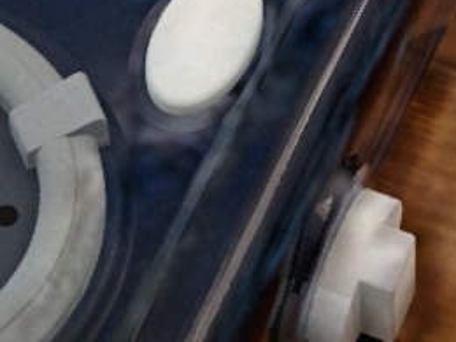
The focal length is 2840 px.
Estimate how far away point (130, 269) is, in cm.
45.3
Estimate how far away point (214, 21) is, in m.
0.475
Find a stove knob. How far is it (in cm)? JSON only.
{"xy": [379, 286], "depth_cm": 46.6}
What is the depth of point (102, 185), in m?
0.456
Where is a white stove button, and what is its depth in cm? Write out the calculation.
Location: (181, 48)
Edges: (159, 19), (248, 63)
Size in the image = √((248 - 159)² + (63 - 19)²) = 99 px
Physical size ≈ 1.7 cm
Distance from the camera = focal length · physical size / size in the image = 2840 · 1.7 / 99 = 48.8 cm
